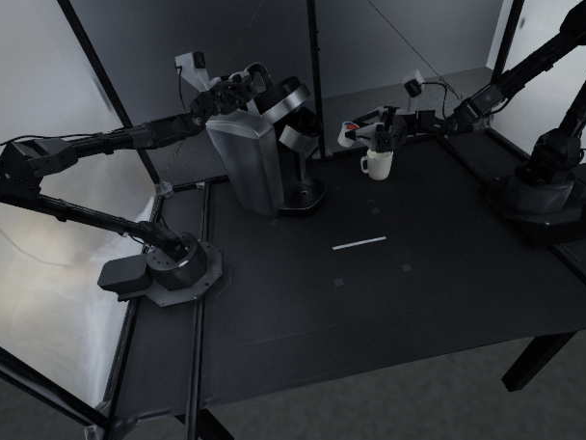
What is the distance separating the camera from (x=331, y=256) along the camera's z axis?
847mm

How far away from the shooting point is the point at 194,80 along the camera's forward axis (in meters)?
0.679

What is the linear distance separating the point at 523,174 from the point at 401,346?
1.760ft

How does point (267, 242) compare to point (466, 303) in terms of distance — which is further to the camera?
point (267, 242)

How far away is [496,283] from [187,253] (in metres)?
0.711

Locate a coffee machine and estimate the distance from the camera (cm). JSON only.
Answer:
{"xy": [252, 156], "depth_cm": 83.6}

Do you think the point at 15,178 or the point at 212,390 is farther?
the point at 212,390

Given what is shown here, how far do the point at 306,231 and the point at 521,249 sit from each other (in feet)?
1.760

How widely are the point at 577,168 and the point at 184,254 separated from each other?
101.6 cm

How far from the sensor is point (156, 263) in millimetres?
744

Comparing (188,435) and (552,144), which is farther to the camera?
(552,144)

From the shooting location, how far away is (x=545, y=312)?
667mm

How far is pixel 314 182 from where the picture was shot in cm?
103.3

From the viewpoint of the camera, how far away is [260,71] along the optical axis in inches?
32.95

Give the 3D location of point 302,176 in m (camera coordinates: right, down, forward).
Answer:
(0.030, -0.143, 1.049)

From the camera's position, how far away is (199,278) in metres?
0.790

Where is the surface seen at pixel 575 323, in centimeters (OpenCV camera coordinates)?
(56.2, 20.6, 64.3)

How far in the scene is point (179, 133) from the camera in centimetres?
65.3

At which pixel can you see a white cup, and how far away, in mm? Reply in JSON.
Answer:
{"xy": [375, 165], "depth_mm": 1010}
